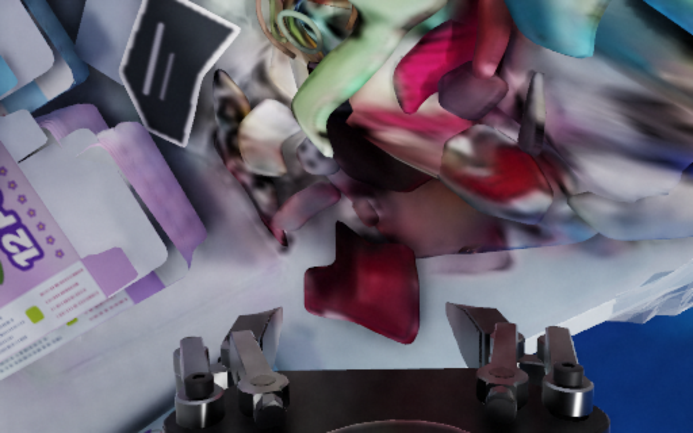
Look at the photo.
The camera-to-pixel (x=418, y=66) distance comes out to 18.9 cm.
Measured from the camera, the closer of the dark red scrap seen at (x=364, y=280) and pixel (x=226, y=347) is pixel (x=226, y=347).
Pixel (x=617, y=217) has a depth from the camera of 24.1 cm.
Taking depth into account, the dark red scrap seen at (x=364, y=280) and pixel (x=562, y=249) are 10.1 cm apart.
